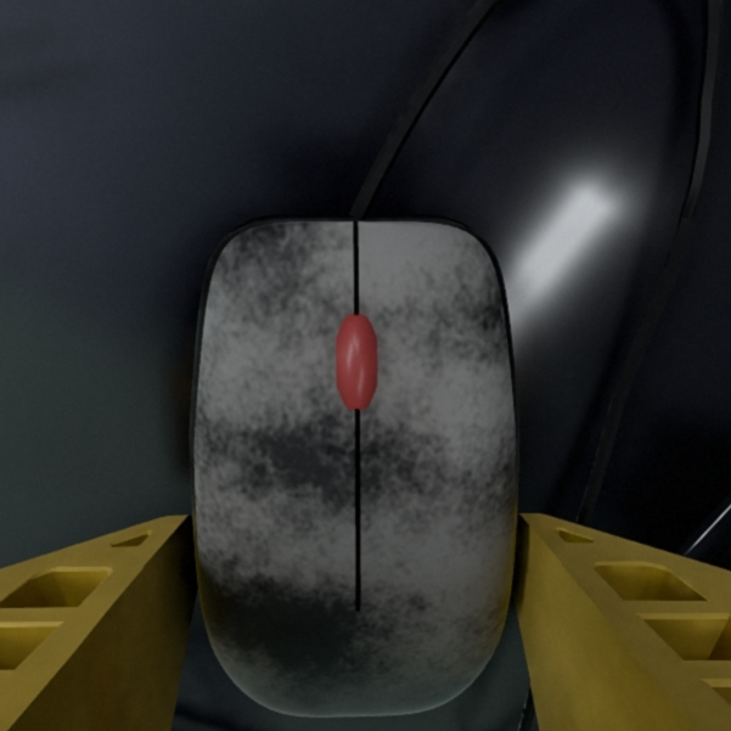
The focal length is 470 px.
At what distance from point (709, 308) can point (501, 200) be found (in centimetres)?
5.0

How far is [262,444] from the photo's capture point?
0.223 feet

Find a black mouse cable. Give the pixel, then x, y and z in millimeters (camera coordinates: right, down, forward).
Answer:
(706,103), at (57, -44, 80)

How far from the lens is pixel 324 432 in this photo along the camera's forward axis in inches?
2.67

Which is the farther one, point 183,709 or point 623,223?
point 183,709

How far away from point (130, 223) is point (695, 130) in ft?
0.342

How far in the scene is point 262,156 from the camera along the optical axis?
8.4 cm

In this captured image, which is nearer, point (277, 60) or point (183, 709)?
point (277, 60)

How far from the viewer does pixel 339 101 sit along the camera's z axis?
0.081 metres

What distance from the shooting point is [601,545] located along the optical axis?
75mm

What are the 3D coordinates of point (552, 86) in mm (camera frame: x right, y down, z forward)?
(33, -48, 82)

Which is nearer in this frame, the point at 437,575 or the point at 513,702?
the point at 437,575

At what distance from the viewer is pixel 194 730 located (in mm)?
132

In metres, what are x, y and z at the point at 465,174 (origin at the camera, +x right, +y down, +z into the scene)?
(0.018, -0.035, 0.086)

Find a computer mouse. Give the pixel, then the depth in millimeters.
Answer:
(380,453), 69 millimeters

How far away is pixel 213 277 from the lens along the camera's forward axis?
0.071m

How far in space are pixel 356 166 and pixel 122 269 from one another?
0.049m

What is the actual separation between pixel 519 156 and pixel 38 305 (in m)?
0.096

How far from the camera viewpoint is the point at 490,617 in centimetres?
7.7
